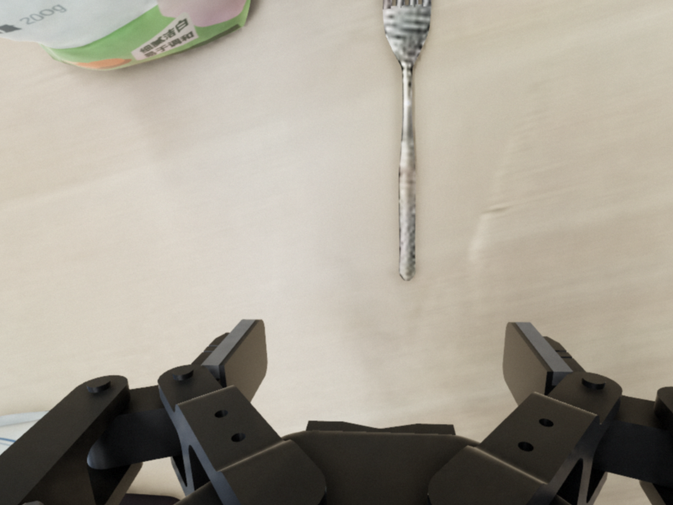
closer to TCP (the surface at (39, 299)/the metal fork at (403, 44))	the metal fork
the surface at (419, 19) forward separation from the gripper tips along the tool axis	90 mm
measured fingertip distance to the surface at (615, 98)	174 mm
